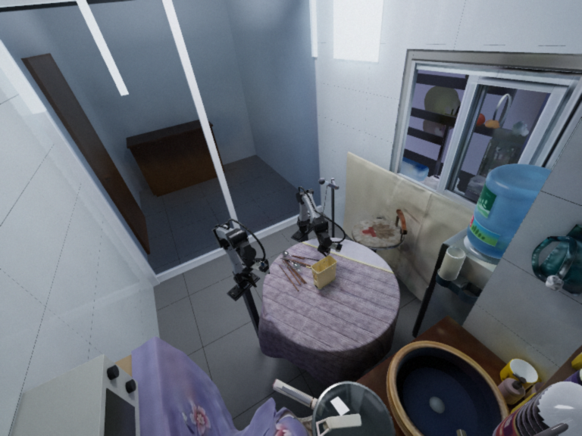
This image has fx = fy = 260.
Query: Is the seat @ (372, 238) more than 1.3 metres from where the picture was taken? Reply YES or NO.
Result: YES
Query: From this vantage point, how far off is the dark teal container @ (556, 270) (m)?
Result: 0.83
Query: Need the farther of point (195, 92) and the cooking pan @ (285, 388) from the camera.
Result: point (195, 92)
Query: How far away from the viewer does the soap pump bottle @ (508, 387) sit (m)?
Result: 1.00
